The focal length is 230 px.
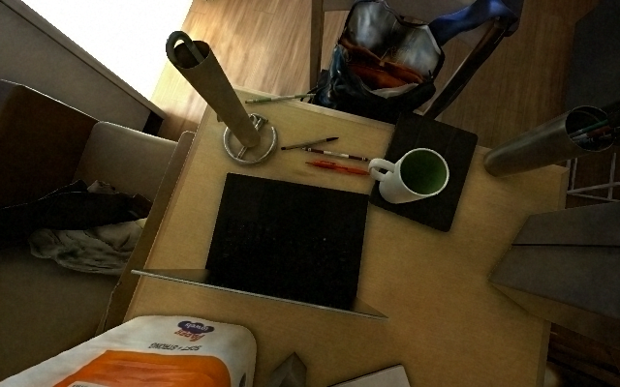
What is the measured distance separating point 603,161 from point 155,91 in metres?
2.732

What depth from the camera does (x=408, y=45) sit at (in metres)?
0.546

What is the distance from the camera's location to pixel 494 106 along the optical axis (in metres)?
1.400

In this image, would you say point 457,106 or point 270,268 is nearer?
point 270,268

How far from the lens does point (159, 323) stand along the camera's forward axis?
0.477 meters

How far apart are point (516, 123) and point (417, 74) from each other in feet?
4.162

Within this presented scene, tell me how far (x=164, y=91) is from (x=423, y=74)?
5.142ft

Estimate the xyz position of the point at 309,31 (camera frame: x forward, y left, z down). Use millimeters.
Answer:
(1525, 3, -1076)

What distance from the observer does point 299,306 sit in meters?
0.517

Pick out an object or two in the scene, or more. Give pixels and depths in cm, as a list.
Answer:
- long tube (235, 114): 42.2 cm
- metal tumbler (535, 154): 42.7 cm
- black laptop (253, 240): 52.9 cm

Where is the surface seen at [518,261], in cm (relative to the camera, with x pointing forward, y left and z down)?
(46.6, -42.3, 13.8)

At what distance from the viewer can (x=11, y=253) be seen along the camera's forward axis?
785 mm

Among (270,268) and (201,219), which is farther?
(201,219)

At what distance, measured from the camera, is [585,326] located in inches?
14.21

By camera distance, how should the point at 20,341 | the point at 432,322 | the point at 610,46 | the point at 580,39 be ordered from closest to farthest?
1. the point at 432,322
2. the point at 20,341
3. the point at 610,46
4. the point at 580,39

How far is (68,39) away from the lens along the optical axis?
2.888 feet

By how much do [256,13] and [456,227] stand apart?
5.922ft

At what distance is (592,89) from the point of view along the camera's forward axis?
118.7cm
